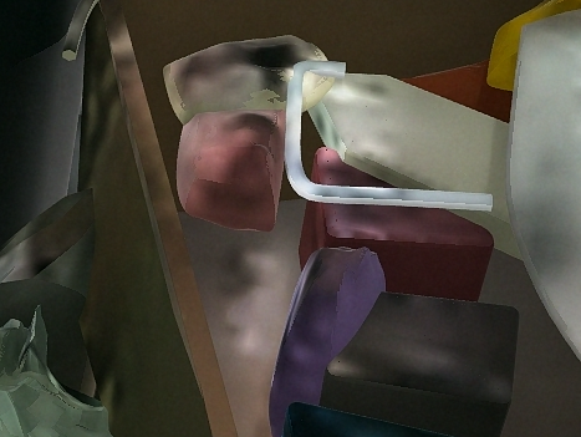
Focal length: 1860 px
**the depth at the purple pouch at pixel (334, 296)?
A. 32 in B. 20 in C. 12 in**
B

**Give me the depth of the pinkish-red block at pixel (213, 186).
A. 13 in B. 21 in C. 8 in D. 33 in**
B

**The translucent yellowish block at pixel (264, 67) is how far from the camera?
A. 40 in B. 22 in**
B

